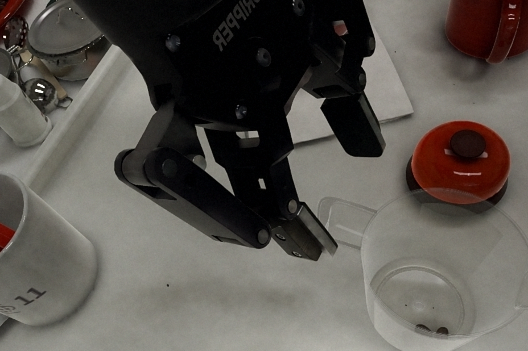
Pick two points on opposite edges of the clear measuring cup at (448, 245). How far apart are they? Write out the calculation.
True size ~ 8.4 cm
Endpoints: (364, 284), (511, 217)
Apparent size = sqrt((511 - 364)**2 + (284 - 217)**2) = 162 px
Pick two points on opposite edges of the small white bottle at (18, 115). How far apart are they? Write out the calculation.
True size ~ 5.7 cm
Endpoints: (1, 97), (42, 141)
Apparent size = sqrt((42 - 1)**2 + (141 - 97)**2) = 60 px
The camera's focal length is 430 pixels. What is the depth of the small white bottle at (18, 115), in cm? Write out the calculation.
Distance from the camera = focal length * true size / apparent size = 430 * 5.7 / 60 = 40.9 cm
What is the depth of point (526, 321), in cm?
27.4
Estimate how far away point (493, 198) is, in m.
0.309
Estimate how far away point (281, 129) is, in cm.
15.7
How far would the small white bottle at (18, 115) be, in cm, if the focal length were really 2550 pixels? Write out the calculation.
Distance from the camera = focal length * true size / apparent size = 2550 * 5.7 / 60 = 242.2 cm
